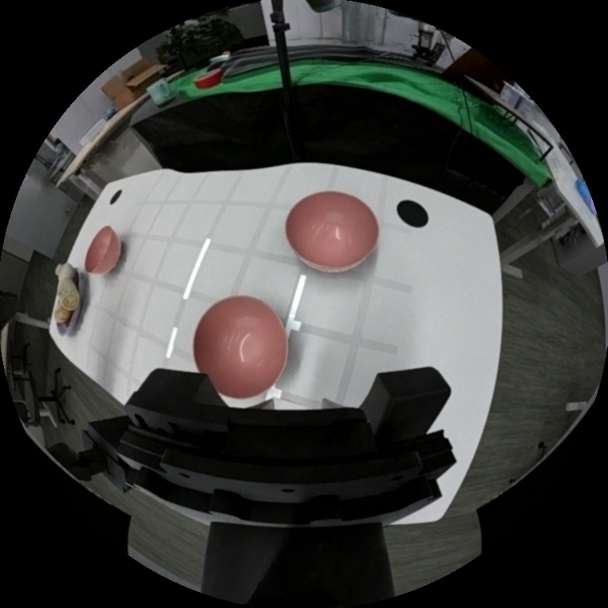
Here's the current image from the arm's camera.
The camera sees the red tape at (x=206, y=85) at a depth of 35.7 centimetres.
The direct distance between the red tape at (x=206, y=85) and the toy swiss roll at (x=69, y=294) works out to 71.9 centimetres.
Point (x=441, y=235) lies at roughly 29.0 centimetres from the camera.
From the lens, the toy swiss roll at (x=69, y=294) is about 26.8 centimetres away.
